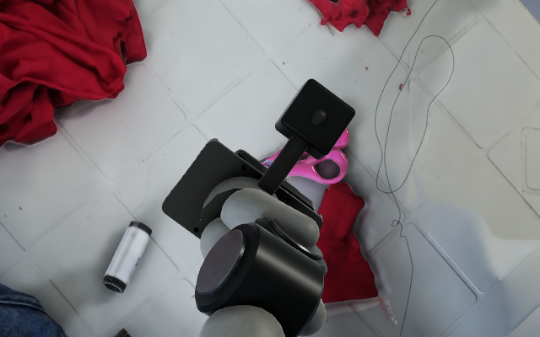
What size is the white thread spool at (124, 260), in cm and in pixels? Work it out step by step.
True size ~ 6.0 cm
Endpoints: (110, 290), (143, 223)
Apparent size = sqrt((143 - 110)**2 + (290 - 223)**2) = 75 px
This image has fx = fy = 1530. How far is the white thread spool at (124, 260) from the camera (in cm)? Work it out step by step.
Distance from the camera = focal length * true size / apparent size = 1530 * 6.0 / 75 = 122.4 cm
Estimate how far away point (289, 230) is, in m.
0.995
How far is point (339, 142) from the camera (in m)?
1.323
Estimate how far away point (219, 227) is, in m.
1.037
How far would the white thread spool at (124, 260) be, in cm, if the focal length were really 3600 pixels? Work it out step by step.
Distance from the camera = focal length * true size / apparent size = 3600 * 6.0 / 75 = 288.0 cm
